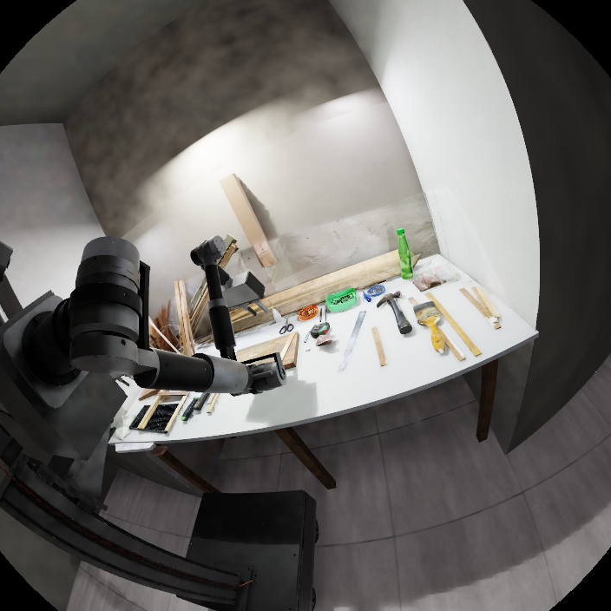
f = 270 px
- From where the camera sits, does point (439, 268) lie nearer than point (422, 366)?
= no
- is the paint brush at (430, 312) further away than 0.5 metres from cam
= yes
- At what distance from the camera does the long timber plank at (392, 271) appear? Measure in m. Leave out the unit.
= 1.134
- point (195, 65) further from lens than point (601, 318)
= yes
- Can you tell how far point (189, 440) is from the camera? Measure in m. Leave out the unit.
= 0.764
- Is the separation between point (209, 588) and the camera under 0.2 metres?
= no
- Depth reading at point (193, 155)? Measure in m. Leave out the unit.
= 1.057
